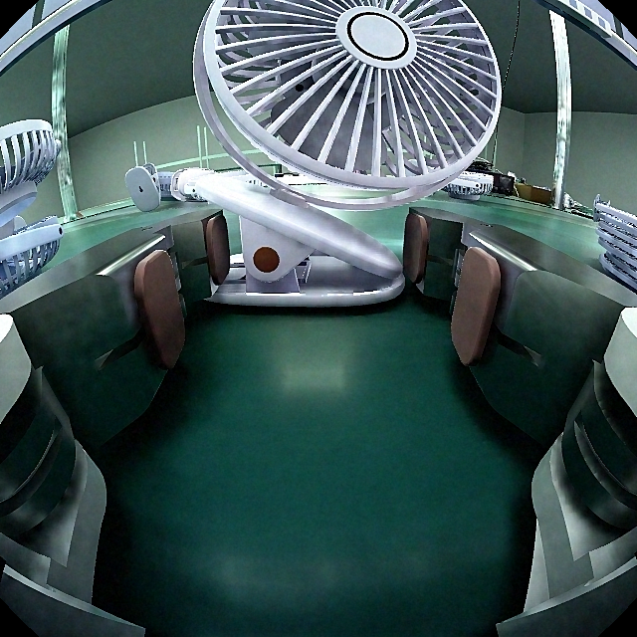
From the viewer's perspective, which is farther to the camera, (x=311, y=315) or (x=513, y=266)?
(x=311, y=315)

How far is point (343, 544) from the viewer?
46 mm

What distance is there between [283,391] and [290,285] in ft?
0.183

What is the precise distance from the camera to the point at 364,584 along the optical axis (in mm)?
39

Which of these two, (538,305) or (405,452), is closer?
(538,305)

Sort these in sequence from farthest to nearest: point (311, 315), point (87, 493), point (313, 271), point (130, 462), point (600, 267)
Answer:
point (600, 267) > point (313, 271) > point (311, 315) > point (130, 462) > point (87, 493)

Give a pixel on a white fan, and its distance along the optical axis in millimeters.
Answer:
(148,179), 497 millimeters

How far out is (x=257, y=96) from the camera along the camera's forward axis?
0.115 m

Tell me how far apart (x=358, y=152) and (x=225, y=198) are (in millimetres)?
70

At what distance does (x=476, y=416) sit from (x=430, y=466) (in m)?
0.023

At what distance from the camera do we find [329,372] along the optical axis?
0.093 metres

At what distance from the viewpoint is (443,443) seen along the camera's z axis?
0.219 feet

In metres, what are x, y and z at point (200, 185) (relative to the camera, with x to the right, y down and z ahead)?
(-0.052, -0.059, 0.113)

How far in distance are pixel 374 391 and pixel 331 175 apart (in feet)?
0.255

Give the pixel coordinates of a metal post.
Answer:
(559, 183)

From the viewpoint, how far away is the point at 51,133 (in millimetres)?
131

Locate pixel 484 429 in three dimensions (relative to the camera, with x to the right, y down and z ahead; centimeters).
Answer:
(4.7, 3.1, 6.9)

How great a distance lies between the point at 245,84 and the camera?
0.262 feet

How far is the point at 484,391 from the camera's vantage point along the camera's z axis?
0.203ft
